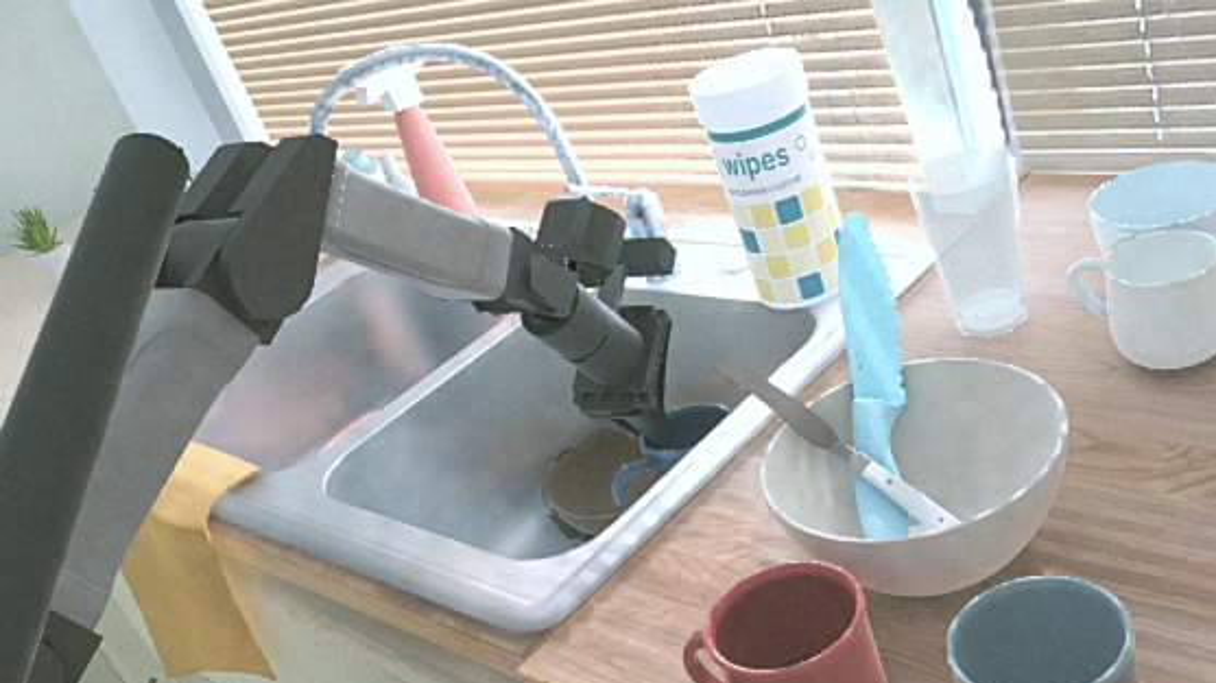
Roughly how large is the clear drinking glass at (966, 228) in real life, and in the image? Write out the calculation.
Actual size ≈ 15.1 cm
Edge pixels: (959, 150), (977, 335)
Apparent size = √((977 − 959)² + (335 − 150)²) = 186 px
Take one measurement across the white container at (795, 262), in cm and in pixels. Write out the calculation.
Actual size ≈ 22.6 cm
Edge pixels: (738, 57), (820, 300)
Apparent size = √((820 − 738)² + (300 − 57)²) = 256 px
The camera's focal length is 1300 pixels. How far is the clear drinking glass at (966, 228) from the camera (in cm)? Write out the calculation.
Depth = focal length × actual size / apparent size = 1300 × 15.1 / 186 = 105.5 cm
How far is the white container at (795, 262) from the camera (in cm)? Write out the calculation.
Depth = focal length × actual size / apparent size = 1300 × 22.6 / 256 = 114.8 cm
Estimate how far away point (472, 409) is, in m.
1.317
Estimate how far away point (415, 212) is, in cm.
90.3
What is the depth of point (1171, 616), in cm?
74.4
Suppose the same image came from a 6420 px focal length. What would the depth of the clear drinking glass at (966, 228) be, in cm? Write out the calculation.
Depth = focal length × actual size / apparent size = 6420 × 15.1 / 186 = 521.2 cm
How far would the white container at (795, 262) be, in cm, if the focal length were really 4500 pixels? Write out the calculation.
Depth = focal length × actual size / apparent size = 4500 × 22.6 / 256 = 397.3 cm
